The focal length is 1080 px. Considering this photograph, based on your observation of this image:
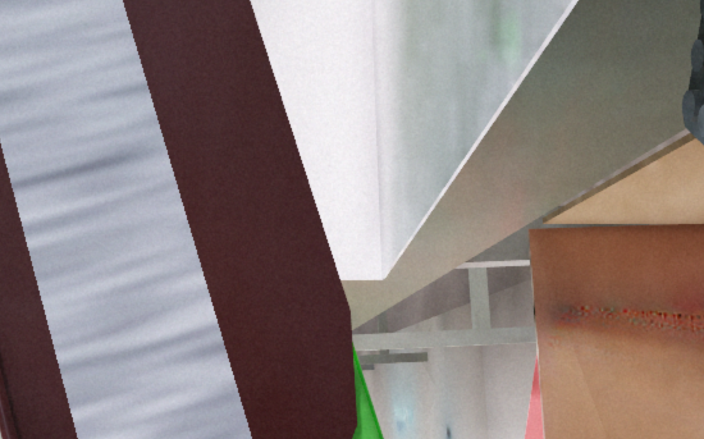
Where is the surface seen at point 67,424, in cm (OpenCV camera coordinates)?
(-1.7, 1.3, 6.5)

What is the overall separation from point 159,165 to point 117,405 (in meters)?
0.016

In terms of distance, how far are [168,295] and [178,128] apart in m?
0.011

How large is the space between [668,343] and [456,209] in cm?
35.8

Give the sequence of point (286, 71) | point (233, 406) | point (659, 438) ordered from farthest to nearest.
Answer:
point (659, 438) → point (286, 71) → point (233, 406)

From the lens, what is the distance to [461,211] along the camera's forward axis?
467mm

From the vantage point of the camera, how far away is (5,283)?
0.067 m

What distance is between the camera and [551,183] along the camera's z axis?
412mm

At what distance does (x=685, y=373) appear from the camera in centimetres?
75.7

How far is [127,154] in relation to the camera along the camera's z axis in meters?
0.070

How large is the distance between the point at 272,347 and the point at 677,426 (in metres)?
0.731

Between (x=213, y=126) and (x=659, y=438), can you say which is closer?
(x=213, y=126)

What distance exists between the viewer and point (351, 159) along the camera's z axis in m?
0.234

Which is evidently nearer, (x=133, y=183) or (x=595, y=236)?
(x=133, y=183)

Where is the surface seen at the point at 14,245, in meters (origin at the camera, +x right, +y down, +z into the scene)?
(-0.021, 0.002, 0.067)

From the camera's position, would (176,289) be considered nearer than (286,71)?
Yes

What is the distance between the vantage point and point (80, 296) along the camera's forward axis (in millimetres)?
67

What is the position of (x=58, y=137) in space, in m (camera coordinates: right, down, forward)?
(-0.019, -0.005, 0.070)

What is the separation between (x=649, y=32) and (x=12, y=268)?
0.642ft

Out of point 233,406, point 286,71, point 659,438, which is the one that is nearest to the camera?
point 233,406

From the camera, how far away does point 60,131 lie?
7.0 cm

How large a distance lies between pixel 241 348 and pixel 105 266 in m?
0.010

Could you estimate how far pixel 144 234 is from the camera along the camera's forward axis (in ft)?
0.226
